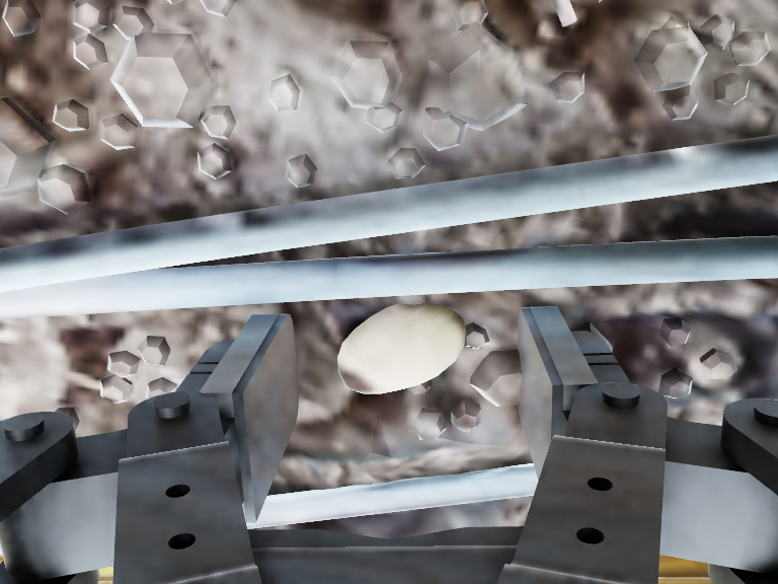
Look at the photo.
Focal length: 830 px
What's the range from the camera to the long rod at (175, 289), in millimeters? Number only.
147
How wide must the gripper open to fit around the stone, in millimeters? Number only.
15
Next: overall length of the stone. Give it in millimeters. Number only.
25
